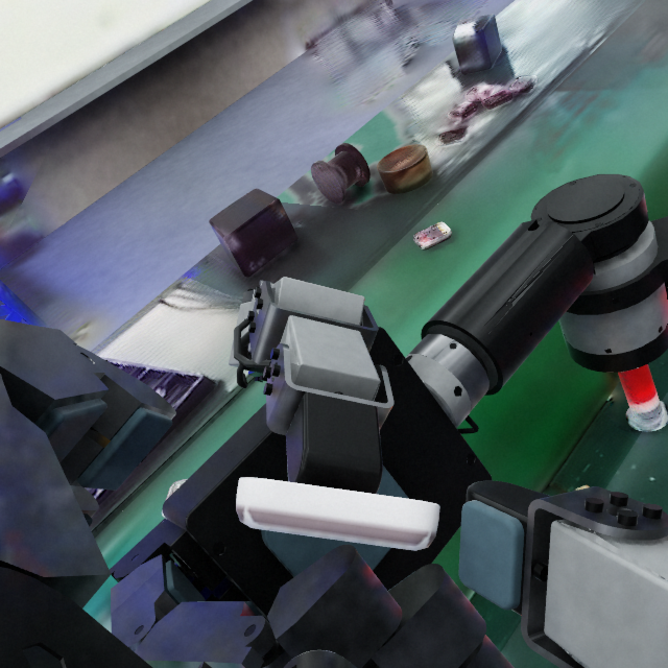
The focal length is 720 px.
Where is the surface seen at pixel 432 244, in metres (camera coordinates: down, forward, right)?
(-0.129, 1.038, 0.143)

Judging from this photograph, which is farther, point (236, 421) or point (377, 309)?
point (377, 309)

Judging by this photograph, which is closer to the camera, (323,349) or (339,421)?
(339,421)

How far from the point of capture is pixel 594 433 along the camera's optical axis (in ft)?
2.213

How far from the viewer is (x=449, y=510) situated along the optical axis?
1.100 ft

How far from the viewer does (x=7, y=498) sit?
0.070 metres

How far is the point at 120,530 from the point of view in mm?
828

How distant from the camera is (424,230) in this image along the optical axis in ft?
3.499

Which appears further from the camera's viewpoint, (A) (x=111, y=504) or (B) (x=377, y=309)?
(B) (x=377, y=309)

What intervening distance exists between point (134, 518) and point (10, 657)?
83.6 cm

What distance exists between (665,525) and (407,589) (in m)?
0.097

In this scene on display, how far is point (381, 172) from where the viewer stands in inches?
47.58

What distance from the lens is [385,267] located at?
3.451 ft

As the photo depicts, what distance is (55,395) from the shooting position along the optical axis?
0.372ft

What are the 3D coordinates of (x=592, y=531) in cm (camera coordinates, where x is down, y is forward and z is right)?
(4.1, 14.8, 5.3)

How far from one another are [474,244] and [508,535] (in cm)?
87.9

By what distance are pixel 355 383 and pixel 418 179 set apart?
102.4cm
